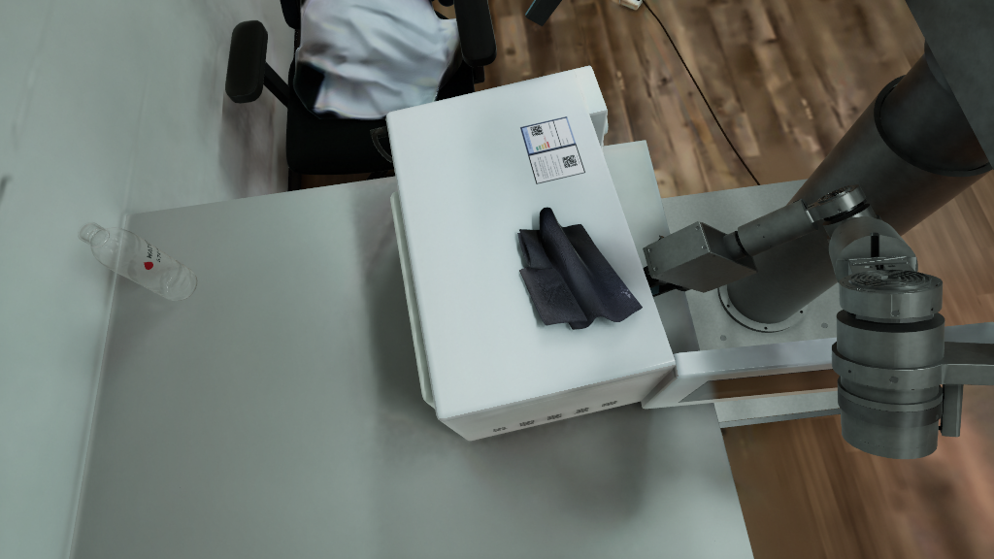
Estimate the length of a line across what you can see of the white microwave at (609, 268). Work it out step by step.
Physical size ≈ 46.5 cm
Opposite edges: (570, 70), (636, 402)
Size in the image = sqrt((636 - 570)^2 + (402 - 70)^2) = 338 px
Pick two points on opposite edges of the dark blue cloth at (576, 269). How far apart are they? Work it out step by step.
Physical size ≈ 10.1 cm
Opposite edges: (533, 302), (600, 252)
Size in the image = sqrt((600 - 533)^2 + (302 - 252)^2) = 84 px
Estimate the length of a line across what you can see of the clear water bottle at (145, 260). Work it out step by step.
Physical size ≈ 6.6 cm
Opposite edges: (134, 282), (153, 245)
Size in the image = sqrt((153 - 134)^2 + (282 - 245)^2) = 42 px
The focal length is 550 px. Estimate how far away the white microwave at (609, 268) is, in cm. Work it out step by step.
Depth = focal length * physical size / size in the image = 550 * 46.5 / 338 = 75.7 cm
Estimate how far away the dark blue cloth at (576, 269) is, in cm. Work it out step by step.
Depth = focal length * physical size / size in the image = 550 * 10.1 / 84 = 66.1 cm
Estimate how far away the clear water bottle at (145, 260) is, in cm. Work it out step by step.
Depth = focal length * physical size / size in the image = 550 * 6.6 / 42 = 86.4 cm
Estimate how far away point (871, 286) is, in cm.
41.3
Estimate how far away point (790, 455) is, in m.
1.490
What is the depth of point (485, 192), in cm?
71.0
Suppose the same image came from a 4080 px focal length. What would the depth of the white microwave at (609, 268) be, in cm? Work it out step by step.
Depth = focal length * physical size / size in the image = 4080 * 46.5 / 338 = 561.3 cm
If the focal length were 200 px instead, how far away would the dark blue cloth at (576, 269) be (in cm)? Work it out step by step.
Depth = focal length * physical size / size in the image = 200 * 10.1 / 84 = 24.0 cm
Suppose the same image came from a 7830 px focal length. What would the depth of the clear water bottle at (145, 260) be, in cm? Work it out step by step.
Depth = focal length * physical size / size in the image = 7830 * 6.6 / 42 = 1230.4 cm
